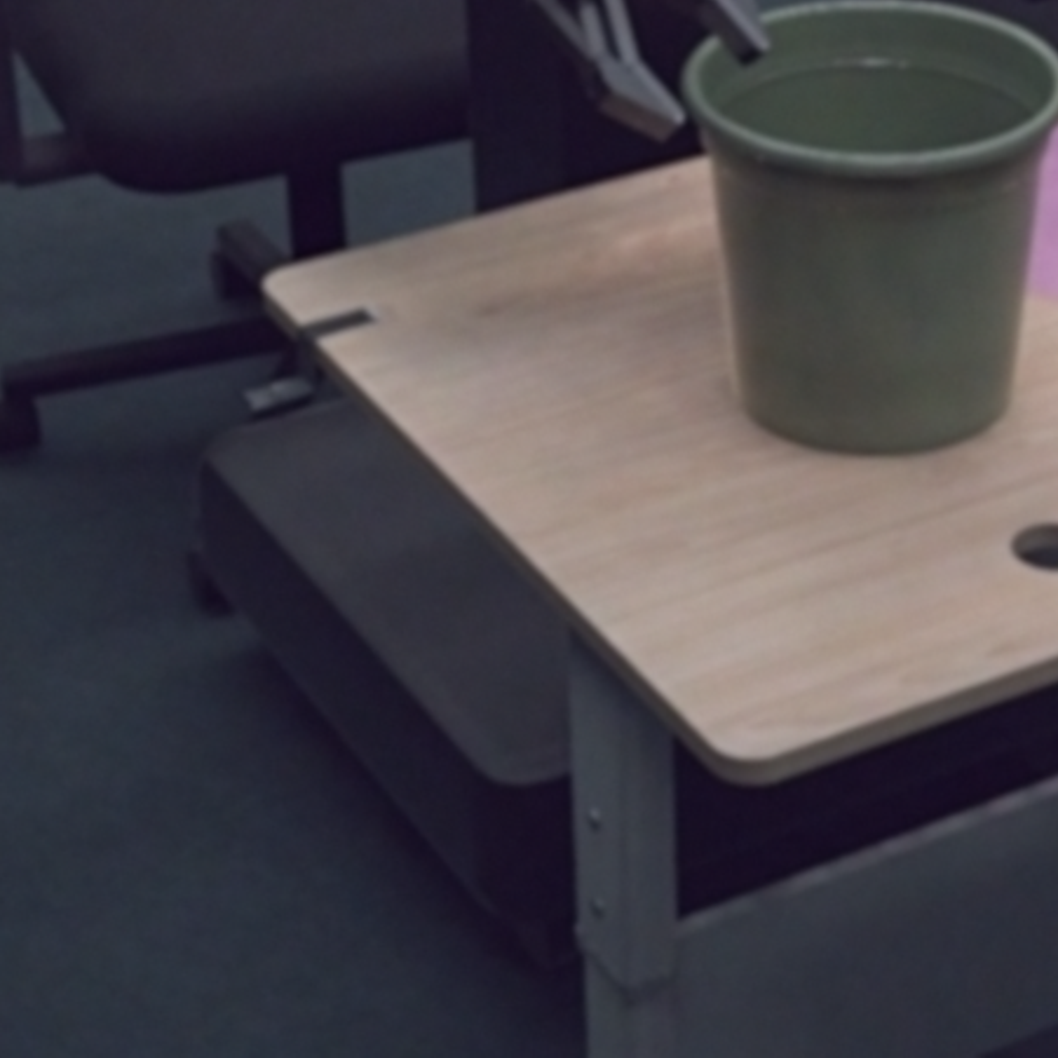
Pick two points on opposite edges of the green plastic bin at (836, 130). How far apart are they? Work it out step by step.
Physical size ≈ 27.4 cm
Edges: (877, 0), (877, 456)
Size in the image = 456 - 0 = 456 px
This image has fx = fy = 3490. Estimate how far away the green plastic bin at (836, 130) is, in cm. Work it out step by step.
Depth = focal length × physical size / size in the image = 3490 × 27.4 / 456 = 209.7 cm
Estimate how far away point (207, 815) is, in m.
2.695
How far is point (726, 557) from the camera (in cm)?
187.6
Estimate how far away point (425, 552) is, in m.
2.624
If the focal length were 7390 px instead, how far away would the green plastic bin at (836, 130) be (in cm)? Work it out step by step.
Depth = focal length × physical size / size in the image = 7390 × 27.4 / 456 = 444.0 cm
